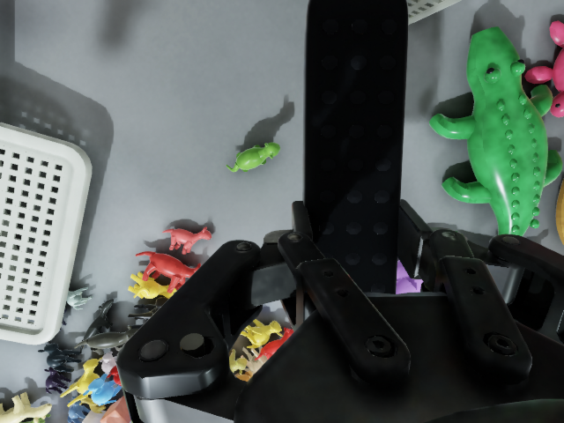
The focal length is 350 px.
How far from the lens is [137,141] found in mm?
295

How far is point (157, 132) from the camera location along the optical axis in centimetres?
29.4

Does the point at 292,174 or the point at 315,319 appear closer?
the point at 315,319

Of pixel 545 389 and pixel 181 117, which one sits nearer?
pixel 545 389

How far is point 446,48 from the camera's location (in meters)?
0.28

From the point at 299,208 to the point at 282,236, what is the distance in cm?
3.4

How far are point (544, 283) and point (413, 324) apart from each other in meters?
0.06

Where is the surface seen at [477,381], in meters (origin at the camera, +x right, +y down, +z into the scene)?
(0.039, 0.034, 0.070)

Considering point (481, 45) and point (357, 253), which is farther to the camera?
point (481, 45)

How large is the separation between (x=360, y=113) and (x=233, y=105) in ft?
0.55

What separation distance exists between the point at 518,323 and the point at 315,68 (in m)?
0.12

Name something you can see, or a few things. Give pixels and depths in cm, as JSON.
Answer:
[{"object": "basket lid", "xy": [34, 147], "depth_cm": 26.3}, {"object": "green crocodile toy", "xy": [501, 165], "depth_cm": 26.4}, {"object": "small toy animal", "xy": [159, 262], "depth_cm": 29.6}]

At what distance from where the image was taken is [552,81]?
29.0cm

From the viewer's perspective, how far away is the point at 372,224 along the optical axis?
154 mm

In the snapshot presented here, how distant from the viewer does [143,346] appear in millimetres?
76

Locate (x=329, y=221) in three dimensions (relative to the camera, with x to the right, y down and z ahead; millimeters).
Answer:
(21, 4, 154)

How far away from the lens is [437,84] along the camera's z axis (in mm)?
290

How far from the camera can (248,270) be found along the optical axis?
115 mm
